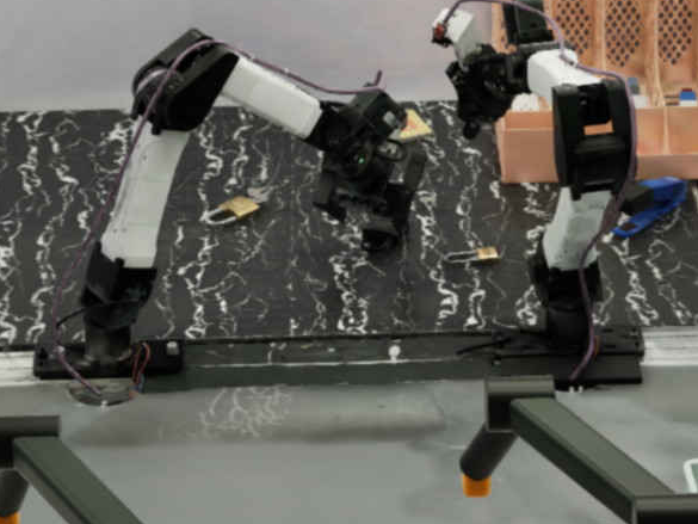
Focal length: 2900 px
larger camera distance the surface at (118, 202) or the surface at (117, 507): The surface at (118, 202)
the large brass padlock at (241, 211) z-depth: 4.20 m
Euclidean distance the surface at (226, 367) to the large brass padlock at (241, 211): 0.41 m
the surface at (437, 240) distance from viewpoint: 4.14 m
